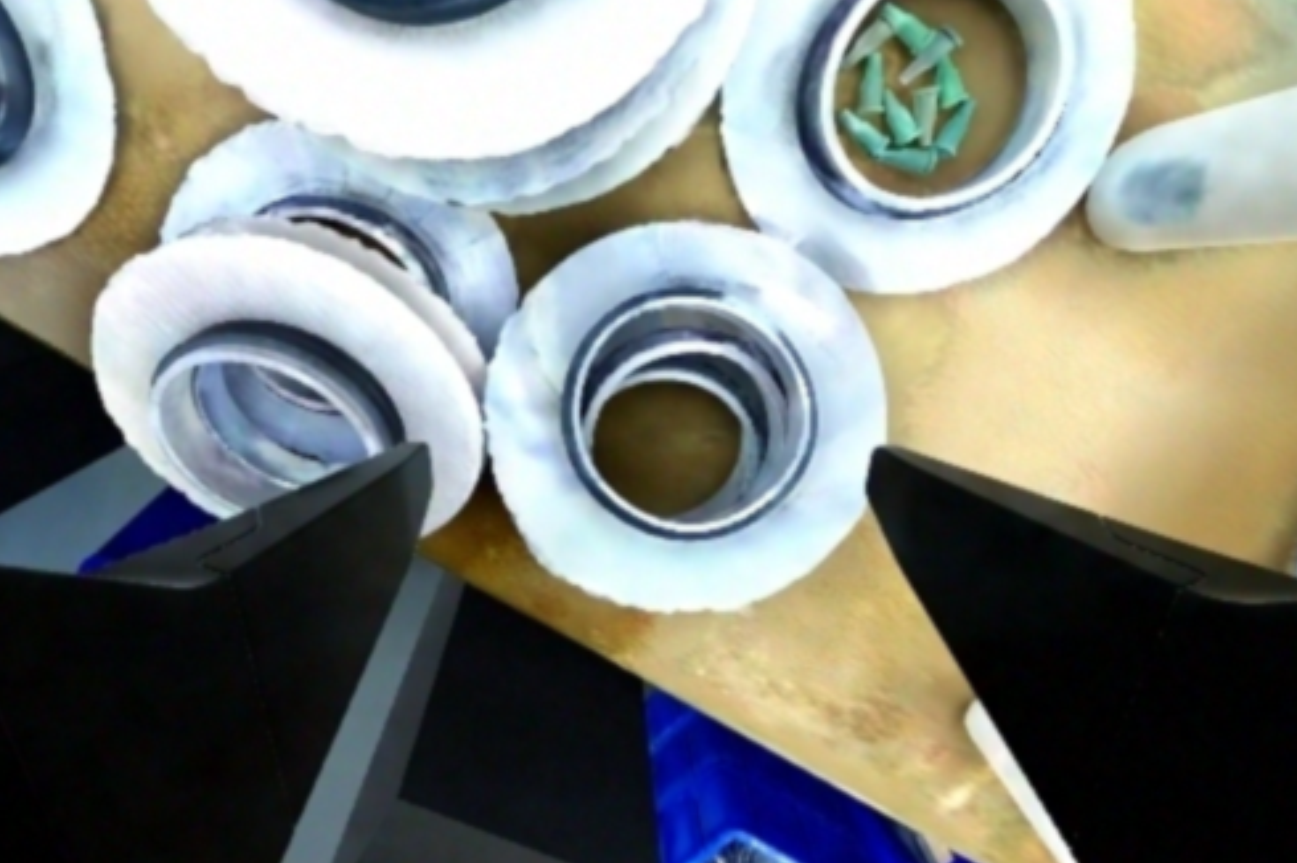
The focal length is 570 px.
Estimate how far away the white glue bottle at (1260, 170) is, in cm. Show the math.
Physical span ≈ 3.3 cm
Opposite edges: (1256, 98), (1266, 243)
Span in the image = √((1266 - 1256)² + (243 - 98)²) = 145 px
Depth = focal length · physical span / span in the image = 570 · 3.3 / 145 = 13.0 cm
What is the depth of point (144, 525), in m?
0.531
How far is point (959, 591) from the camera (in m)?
0.082
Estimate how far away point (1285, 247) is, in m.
0.172
